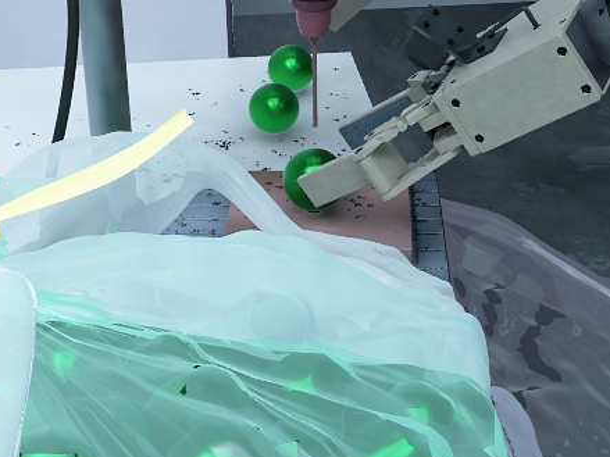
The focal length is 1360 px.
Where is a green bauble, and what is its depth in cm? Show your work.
Pixel: (271, 110)
Endpoints: (274, 83), (274, 134)
Span in pixels = 134 - 83 = 51 px
Real span ≈ 3.8 cm
Depth = focal length * real span / span in pixels = 1360 * 3.8 / 51 = 101.3 cm
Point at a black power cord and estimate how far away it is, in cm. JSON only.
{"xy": [72, 18], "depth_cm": 69.5}
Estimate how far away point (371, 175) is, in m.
0.732
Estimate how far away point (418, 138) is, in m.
2.711
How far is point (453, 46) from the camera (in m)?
0.727
